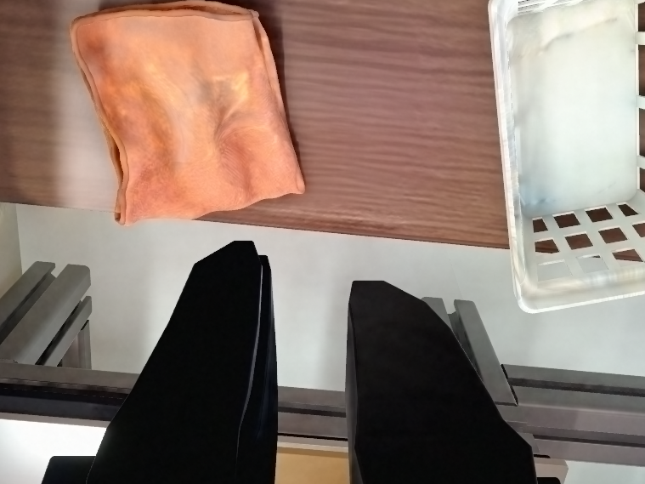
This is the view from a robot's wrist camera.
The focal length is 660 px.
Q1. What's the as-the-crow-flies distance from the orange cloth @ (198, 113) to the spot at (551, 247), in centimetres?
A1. around 20.5 cm

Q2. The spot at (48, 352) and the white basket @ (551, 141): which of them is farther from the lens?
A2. the spot at (48, 352)

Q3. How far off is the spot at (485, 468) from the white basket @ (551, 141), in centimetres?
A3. around 30.5 cm

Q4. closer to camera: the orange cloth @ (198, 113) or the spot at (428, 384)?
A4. the spot at (428, 384)

